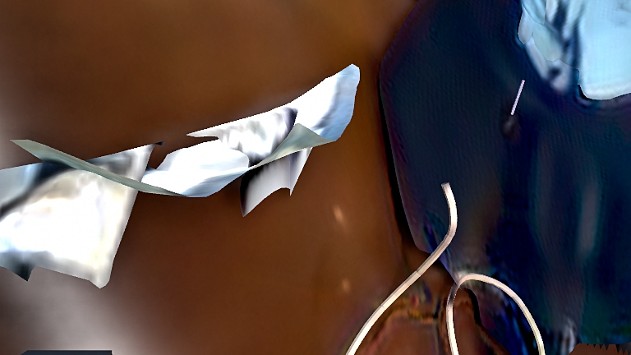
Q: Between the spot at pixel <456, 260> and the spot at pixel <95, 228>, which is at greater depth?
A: the spot at pixel <456, 260>
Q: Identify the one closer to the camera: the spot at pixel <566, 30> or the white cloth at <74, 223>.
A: the white cloth at <74, 223>
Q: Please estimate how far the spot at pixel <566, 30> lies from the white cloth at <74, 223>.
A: 46.0 centimeters
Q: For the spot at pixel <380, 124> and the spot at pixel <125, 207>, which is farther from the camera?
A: the spot at pixel <380, 124>
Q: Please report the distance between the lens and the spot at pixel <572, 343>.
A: 54.0 centimeters
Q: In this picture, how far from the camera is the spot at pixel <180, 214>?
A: 29.9 centimeters
